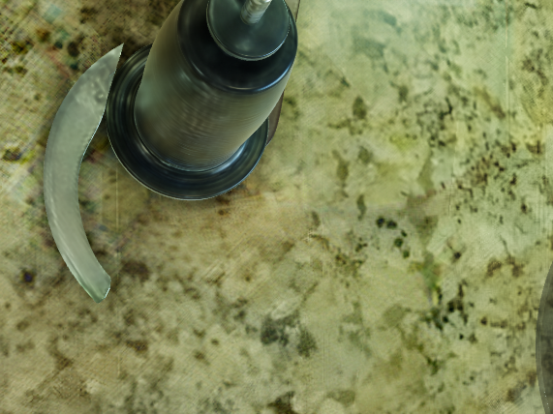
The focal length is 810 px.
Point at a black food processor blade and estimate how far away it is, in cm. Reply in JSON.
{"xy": [193, 137], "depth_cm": 26.6}
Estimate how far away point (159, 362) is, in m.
0.333
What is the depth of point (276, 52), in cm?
22.6
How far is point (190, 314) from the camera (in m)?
0.337
